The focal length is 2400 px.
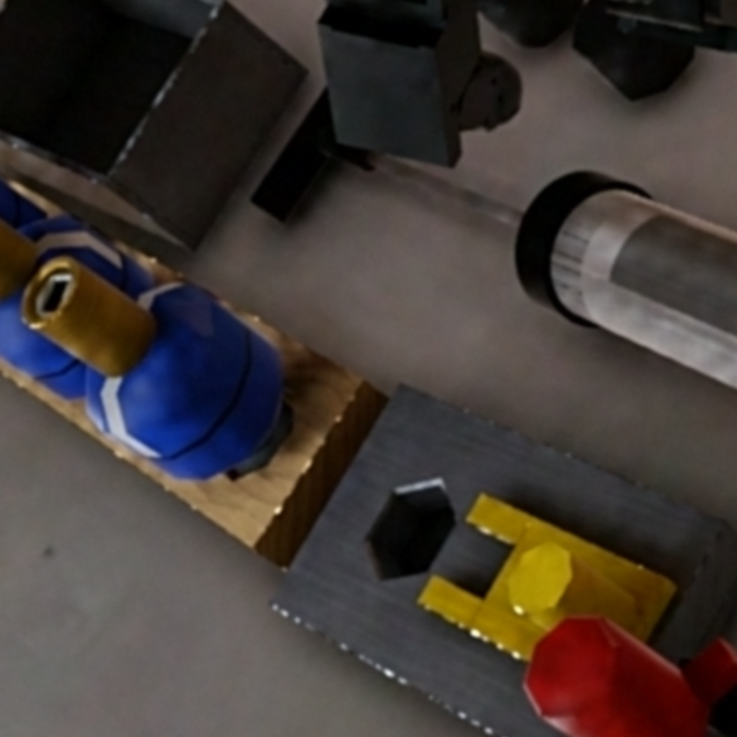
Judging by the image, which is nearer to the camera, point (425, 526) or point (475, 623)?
point (475, 623)

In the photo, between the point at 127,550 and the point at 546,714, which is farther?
the point at 127,550

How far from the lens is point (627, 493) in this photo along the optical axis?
58.2 cm

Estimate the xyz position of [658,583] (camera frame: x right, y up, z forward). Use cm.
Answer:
(6.7, -5.0, 55.4)

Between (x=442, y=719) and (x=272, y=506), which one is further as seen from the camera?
(x=272, y=506)

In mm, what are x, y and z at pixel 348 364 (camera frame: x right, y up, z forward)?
(-6, 1, 701)

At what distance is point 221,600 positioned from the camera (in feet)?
2.26

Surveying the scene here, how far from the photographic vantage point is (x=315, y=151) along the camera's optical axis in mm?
744

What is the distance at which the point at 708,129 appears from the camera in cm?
65.2

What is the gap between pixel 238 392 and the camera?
2.120 ft

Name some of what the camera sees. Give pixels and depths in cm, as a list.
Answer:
- valve key [669,715]: 48.2 cm
- tub [170,59]: 83.2 cm

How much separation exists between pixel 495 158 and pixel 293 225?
3.08 inches

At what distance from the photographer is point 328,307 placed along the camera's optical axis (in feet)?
2.36

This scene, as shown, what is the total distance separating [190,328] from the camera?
64.1 cm

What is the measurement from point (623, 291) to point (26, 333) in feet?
0.63

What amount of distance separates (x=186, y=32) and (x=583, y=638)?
0.40 meters

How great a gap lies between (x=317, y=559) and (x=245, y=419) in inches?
1.69

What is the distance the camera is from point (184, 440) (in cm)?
64.6
